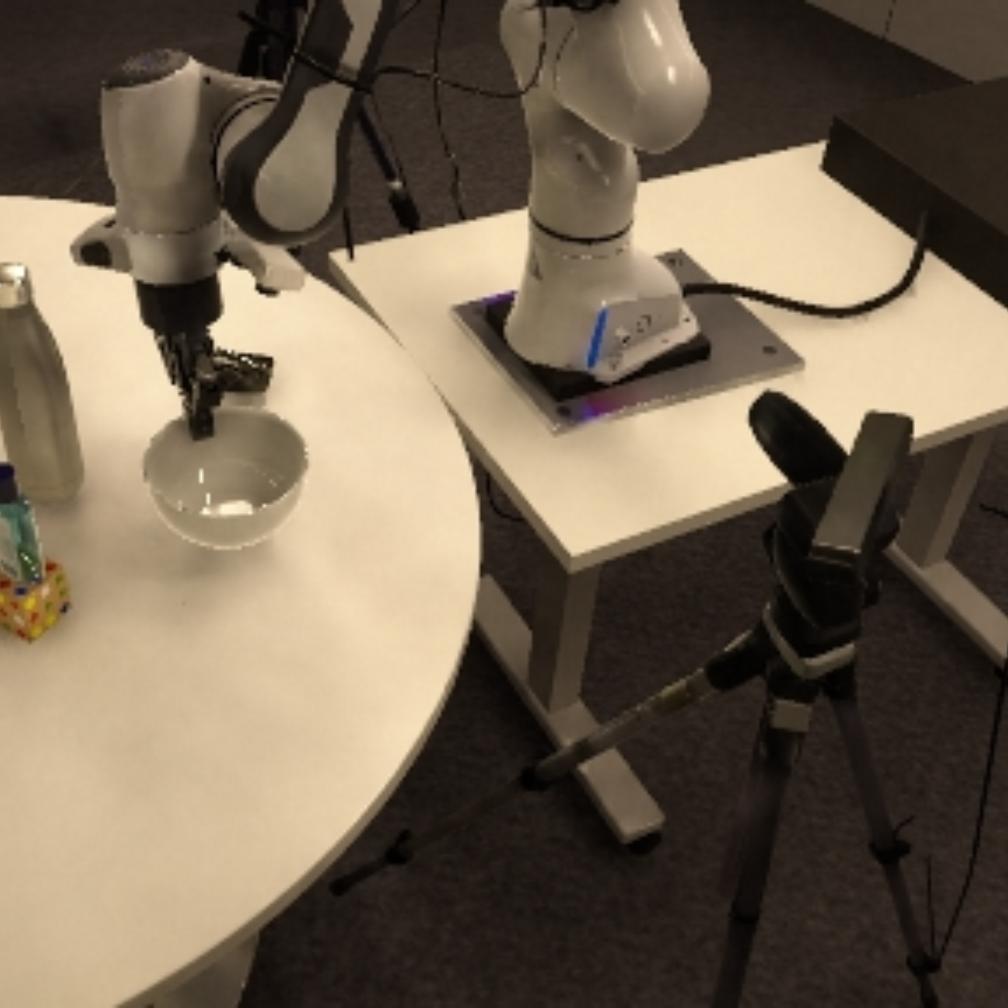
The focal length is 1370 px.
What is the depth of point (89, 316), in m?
1.584
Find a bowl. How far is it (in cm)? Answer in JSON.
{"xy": [208, 481], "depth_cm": 133.1}
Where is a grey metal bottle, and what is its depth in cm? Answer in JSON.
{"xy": [22, 404], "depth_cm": 125.3}
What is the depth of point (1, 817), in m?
1.086
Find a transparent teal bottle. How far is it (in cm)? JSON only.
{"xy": [12, 547], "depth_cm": 116.5}
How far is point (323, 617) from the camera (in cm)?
126.3
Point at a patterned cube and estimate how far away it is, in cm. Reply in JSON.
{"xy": [47, 600], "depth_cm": 121.3}
